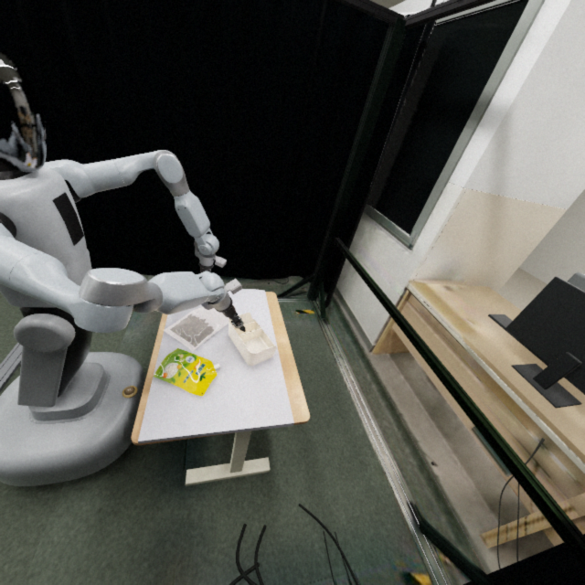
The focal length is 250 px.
Euclidean distance the yellow spouted pouch at <183, 367> to point <369, 366> ... 1.52 m
farther from camera (point <369, 366> vs the yellow spouted pouch at <183, 367>) ... Point <369, 366>
more remote of point <298, 481> and point <412, 97> ... Point <412, 97>
point <70, 577> or point <225, 444> in front ... Point <70, 577>
